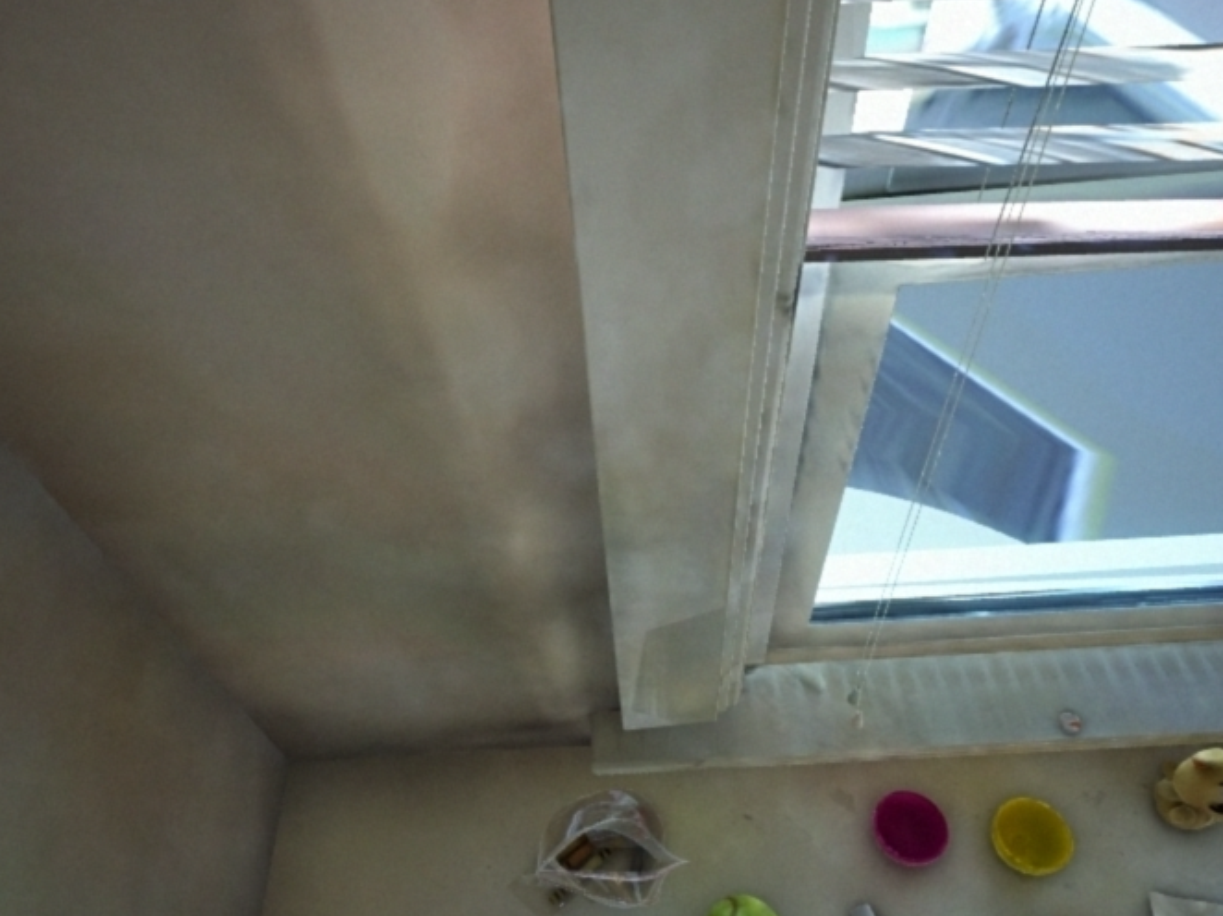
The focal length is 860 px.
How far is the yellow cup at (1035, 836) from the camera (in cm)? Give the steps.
True size ≈ 6.3 cm
Edge pixels: (992, 836), (1071, 836)
Size in pixels = 1071 - 992 = 79 px
Distance = focal length · true size / size in pixels = 860 · 6.3 / 79 = 68.6 cm
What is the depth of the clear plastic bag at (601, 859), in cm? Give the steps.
True size ≈ 13.6 cm
Edge pixels: (525, 906), (661, 822)
Size in pixels = √((661 - 525)² + (906 - 822)²) = 160 px
Distance = focal length · true size / size in pixels = 860 · 13.6 / 160 = 73.1 cm
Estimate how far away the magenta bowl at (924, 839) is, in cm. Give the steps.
True size ≈ 6.2 cm
Edge pixels: (911, 792), (911, 865)
Size in pixels = 865 - 792 = 73 px
Distance = focal length · true size / size in pixels = 860 · 6.2 / 73 = 73.0 cm
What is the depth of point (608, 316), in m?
0.397
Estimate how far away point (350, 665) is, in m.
0.698
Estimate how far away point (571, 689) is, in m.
0.736
